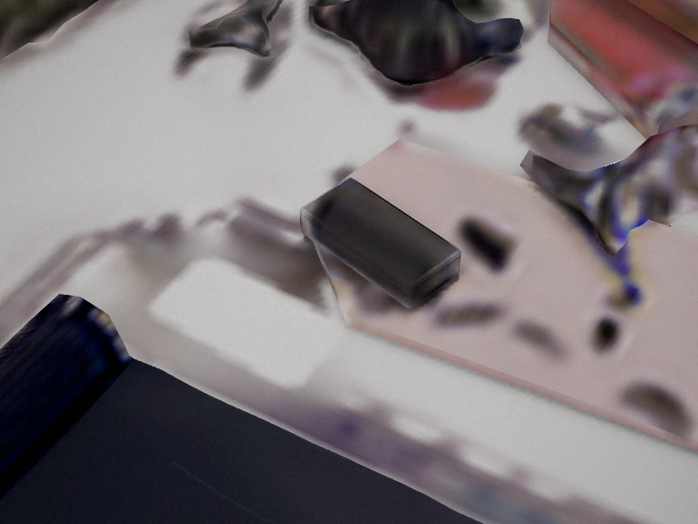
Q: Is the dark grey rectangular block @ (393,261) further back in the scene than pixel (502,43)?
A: No
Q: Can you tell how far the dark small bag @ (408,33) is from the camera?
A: Around 111.8 centimetres
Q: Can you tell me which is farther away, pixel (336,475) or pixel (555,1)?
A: Pixel (555,1)
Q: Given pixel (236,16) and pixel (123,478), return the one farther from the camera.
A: Pixel (236,16)
